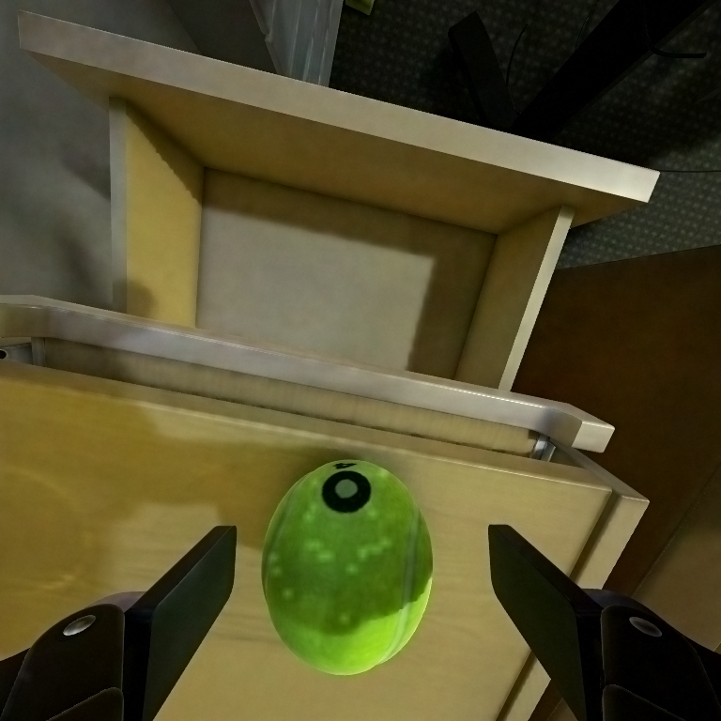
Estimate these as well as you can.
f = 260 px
Which is the more faraway one, the yellow green ball located at 338,565 or the point at 498,73?
a: the yellow green ball located at 338,565 b: the point at 498,73

b: the point at 498,73

Quick one: depth of the point at 387,377?
a: 11.4 in b: 6.5 in c: 3.7 in d: 20.0 in

b: 6.5 in

Need depth of the point at 87,101 from the camera.
a: 14.3 in b: 9.9 in

b: 9.9 in

